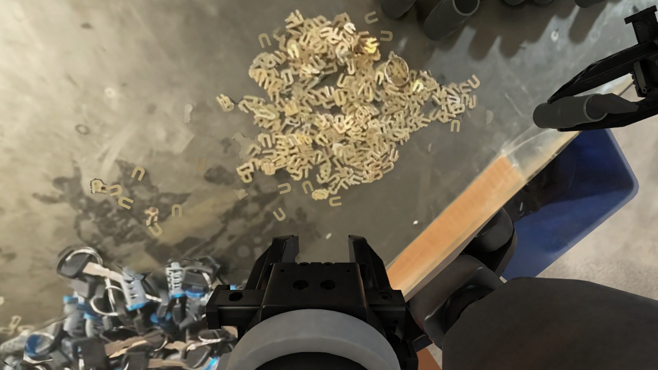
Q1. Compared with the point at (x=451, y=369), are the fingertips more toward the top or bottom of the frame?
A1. The fingertips are closer to the top edge than the point at (x=451, y=369).

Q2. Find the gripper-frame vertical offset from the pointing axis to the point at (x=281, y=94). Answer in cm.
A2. It's 9.1 centimetres up.

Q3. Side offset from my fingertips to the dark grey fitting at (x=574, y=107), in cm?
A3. Looks like 19.5 centimetres right.

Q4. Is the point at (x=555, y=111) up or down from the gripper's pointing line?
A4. Go up.

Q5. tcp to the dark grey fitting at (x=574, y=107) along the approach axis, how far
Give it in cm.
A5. I'd say 5.6 centimetres.

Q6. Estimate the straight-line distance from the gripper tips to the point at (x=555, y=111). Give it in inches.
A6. I estimate 8.6 inches.

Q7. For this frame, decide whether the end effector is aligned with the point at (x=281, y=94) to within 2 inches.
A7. no

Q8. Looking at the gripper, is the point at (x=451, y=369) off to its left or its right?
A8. Easy: right.

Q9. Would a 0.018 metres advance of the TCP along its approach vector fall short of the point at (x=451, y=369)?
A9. yes

